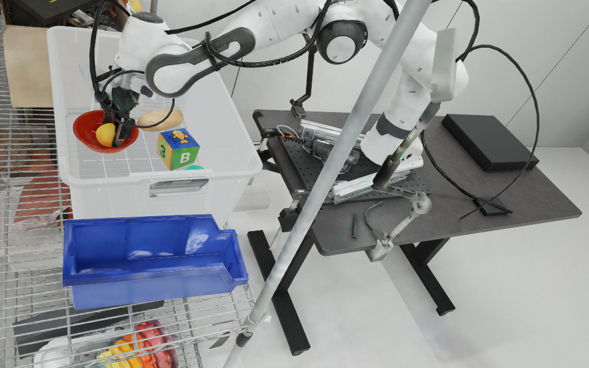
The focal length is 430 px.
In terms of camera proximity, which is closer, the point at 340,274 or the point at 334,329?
the point at 334,329

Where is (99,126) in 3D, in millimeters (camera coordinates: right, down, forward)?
(-516, -152, 1147)

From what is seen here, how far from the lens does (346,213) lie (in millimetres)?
1246

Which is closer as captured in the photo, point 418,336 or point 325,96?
point 418,336

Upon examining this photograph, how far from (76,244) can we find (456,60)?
2.634 feet

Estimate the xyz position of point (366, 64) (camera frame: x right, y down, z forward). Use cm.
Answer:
(39.9, -66.8, 241.1)

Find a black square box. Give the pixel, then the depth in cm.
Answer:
(509,150), 175.5 cm

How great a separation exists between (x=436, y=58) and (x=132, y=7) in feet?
4.517

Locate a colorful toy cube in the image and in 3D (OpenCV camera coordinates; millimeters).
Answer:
(173,148), at (-318, -95, 1139)

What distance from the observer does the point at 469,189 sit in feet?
5.071

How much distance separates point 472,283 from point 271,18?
75.16 inches

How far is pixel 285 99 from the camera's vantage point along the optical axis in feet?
7.873

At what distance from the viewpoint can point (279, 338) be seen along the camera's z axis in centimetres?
173.8

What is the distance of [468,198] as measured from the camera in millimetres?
1504

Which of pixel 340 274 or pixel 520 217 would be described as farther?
pixel 340 274

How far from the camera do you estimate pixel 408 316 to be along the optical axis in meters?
2.023

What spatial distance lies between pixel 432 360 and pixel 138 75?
65.47 inches

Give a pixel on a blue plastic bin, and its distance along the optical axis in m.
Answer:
(109,246), 0.917 m

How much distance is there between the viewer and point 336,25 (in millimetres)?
971

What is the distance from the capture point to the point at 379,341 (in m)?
1.877
